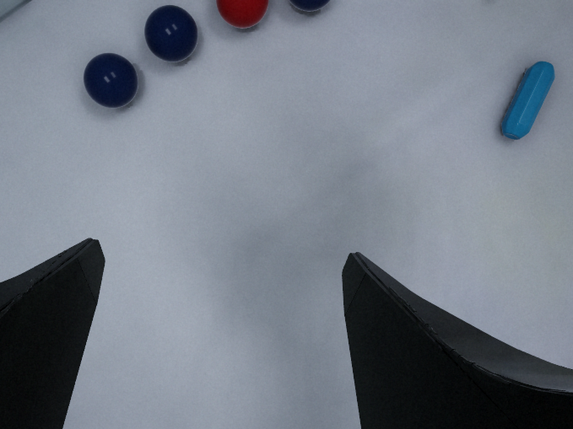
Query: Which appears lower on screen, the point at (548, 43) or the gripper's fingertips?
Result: the gripper's fingertips
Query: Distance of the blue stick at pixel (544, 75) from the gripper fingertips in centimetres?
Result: 29.7 cm
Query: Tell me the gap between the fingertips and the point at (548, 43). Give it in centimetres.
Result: 32.5 cm
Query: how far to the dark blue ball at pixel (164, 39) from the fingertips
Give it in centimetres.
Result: 21.5 cm
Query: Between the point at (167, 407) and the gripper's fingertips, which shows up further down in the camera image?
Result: the point at (167, 407)
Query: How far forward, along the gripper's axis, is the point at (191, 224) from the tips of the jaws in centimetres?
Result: 12.9 cm
